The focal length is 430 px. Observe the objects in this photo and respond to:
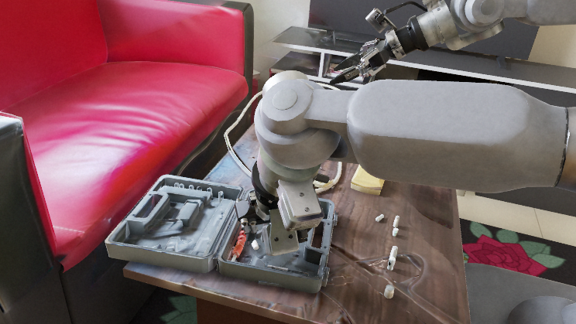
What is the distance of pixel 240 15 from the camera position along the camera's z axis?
1565 millimetres

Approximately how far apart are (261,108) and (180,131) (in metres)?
0.790

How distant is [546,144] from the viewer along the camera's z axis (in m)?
0.353

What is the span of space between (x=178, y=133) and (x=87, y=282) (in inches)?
17.67

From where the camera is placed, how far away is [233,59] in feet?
5.435

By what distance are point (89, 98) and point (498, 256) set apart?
55.77 inches

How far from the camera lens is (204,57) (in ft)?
5.488

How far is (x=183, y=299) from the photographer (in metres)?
1.209

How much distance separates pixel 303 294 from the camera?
64.9 centimetres

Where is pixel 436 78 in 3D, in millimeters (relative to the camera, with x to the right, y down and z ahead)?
(615, -347, 1802)

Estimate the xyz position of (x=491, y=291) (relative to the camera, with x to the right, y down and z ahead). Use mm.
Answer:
(445, 285, 950)

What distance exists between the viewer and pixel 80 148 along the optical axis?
3.452 feet

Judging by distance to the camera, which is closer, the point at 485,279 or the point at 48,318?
the point at 48,318

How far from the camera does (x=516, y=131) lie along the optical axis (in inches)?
13.81

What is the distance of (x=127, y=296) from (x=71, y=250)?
1.018 ft

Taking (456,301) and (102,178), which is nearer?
(456,301)
